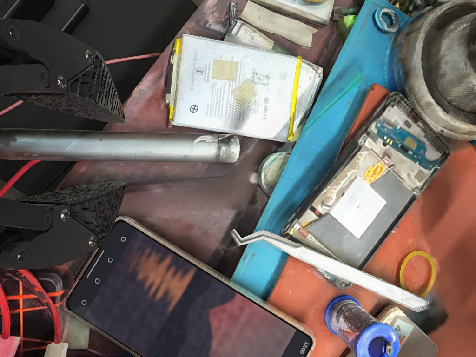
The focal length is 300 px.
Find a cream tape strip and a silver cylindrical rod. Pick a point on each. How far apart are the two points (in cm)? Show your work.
Cream tape strip: at (286, 28), depth ≈ 24.7 cm
Silver cylindrical rod: at (176, 148), depth ≈ 21.8 cm
Gap in the image plane ≈ 13.0 cm
Depth gap = 24.7 - 21.8 = 2.9 cm
Straight-line distance = sqrt(gap in the image plane^2 + depth gap^2) = sqrt(13.0^2 + 2.9^2) = 13.3 cm
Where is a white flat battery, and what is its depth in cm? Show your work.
Pixel: (261, 101)
Opposite edges: (167, 78), (310, 107)
Apparent span = sqrt((310 - 167)^2 + (107 - 78)^2) = 146 px
True span ≈ 11.3 cm
Distance from the camera = focal length * true span / apparent span = 300 * 11.3 / 146 = 23.2 cm
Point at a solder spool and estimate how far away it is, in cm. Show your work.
Pixel: (373, 333)
Opposite edges: (349, 347), (373, 316)
Apparent span = sqrt((373 - 349)^2 + (347 - 316)^2) = 39 px
True span ≈ 2.6 cm
Distance from the camera = focal length * true span / apparent span = 300 * 2.6 / 39 = 20.0 cm
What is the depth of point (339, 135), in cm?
23.9
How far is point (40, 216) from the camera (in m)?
0.109
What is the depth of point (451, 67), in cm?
21.3
